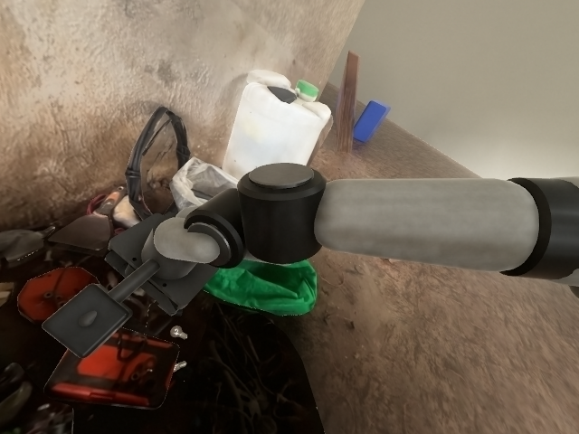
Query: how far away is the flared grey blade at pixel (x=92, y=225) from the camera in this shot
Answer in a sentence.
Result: The depth of the flared grey blade at pixel (x=92, y=225) is 49 cm.
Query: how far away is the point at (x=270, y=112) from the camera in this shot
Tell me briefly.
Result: The depth of the point at (x=270, y=112) is 61 cm.
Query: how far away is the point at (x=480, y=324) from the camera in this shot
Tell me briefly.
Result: The depth of the point at (x=480, y=324) is 88 cm.
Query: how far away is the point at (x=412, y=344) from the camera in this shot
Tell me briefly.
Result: The depth of the point at (x=412, y=344) is 68 cm.
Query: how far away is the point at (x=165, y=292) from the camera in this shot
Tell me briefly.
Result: The depth of the point at (x=165, y=292) is 25 cm.
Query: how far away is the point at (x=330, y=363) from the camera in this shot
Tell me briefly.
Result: The depth of the point at (x=330, y=363) is 54 cm.
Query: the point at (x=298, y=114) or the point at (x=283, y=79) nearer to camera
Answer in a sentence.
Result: Looking at the point at (x=298, y=114) and the point at (x=283, y=79), the camera sits closer to the point at (x=298, y=114).
